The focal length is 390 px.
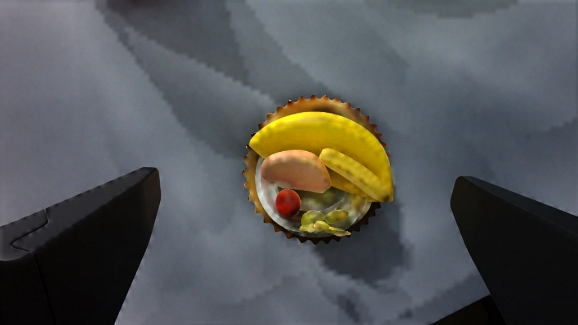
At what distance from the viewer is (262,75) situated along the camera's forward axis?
0.692ft

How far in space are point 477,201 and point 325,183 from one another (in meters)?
0.060

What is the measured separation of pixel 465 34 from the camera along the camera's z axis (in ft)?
0.710

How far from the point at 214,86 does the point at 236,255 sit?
9.2 centimetres

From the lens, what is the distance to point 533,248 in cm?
8.4

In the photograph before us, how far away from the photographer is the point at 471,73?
217 millimetres

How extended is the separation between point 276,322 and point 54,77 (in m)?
0.177

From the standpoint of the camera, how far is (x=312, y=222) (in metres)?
0.150

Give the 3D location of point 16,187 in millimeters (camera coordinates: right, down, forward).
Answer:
(-143, 13, 206)

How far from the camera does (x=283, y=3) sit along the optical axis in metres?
0.210

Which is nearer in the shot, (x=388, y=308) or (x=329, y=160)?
(x=329, y=160)

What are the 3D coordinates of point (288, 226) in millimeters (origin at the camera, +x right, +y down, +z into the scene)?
(0, 27, 164)

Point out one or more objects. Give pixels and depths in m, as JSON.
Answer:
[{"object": "cupcake", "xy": [318, 150], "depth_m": 0.152}]

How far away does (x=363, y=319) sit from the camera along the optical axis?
21.8cm

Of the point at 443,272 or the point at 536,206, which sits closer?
the point at 536,206

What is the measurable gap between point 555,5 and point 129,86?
0.783 ft

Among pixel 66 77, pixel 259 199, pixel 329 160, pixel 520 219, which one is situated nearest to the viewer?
pixel 520 219

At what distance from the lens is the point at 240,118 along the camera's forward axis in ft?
0.692
